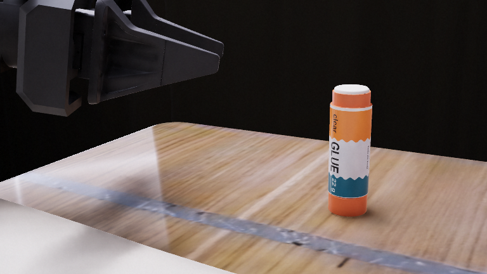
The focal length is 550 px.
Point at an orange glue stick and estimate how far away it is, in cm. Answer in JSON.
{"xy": [341, 188], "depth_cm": 38.1}
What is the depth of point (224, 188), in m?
0.443
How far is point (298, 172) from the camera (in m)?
0.476
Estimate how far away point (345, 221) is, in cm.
37.9
